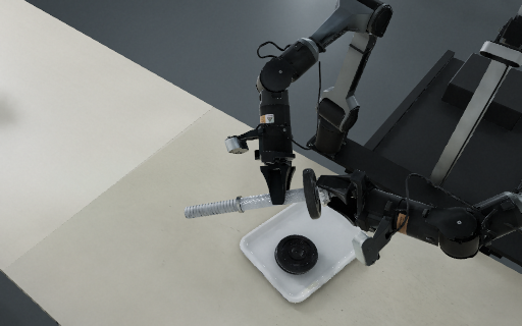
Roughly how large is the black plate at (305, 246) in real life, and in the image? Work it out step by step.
Real span: about 9.5 cm
Opposite edges: (275, 253), (317, 253)
Span in the image = 317 - 275 = 42 px
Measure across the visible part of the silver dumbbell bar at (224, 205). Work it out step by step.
Real span: about 17.4 cm
Opposite edges: (184, 210), (271, 200)
Span in the image = sqrt((271 - 184)^2 + (210 - 200)^2) = 88 px
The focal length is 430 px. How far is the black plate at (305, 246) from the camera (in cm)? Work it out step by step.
Distance from the camera = focal length * real span / span in the image = 430 * 9.5 / 42 = 97.3 cm
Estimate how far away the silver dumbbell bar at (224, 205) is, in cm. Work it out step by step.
Distance from the camera = focal length * real span / span in the image = 430 * 17.4 / 88 = 85.0 cm
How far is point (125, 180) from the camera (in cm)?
111.3
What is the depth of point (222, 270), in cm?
95.8
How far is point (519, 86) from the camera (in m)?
1.38
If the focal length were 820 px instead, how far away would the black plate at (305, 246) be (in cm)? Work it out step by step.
Distance from the camera = focal length * real span / span in the image = 820 * 9.5 / 42 = 185.5 cm
